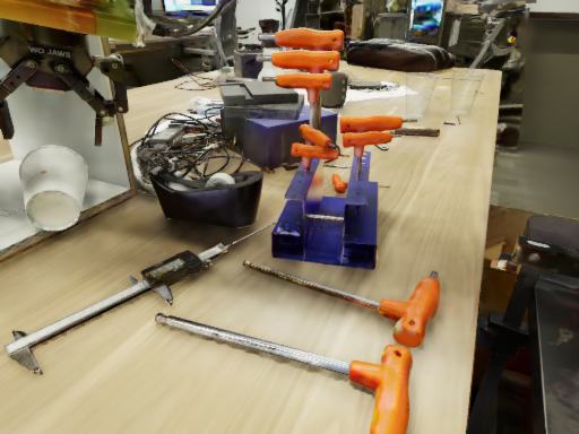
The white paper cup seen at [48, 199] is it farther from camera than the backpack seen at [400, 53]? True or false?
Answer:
false
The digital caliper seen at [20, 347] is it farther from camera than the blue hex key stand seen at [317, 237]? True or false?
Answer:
false
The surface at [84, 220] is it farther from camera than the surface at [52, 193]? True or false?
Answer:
true
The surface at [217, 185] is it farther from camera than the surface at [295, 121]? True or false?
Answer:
false
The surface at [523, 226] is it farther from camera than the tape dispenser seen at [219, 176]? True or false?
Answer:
true
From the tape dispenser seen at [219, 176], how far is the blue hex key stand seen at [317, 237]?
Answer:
approx. 157 mm
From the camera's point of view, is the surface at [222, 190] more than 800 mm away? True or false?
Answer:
false
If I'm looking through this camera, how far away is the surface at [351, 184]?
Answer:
approx. 478 mm
